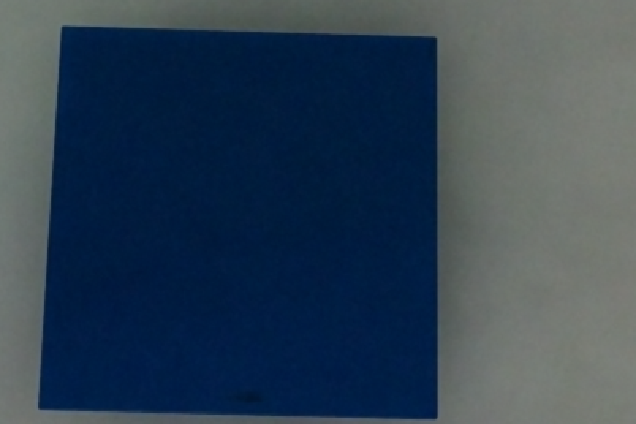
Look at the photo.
For a two-finger grasp, how wide is the blue cube @ (x=238, y=151)?

About 0.050 metres, judging by the image.

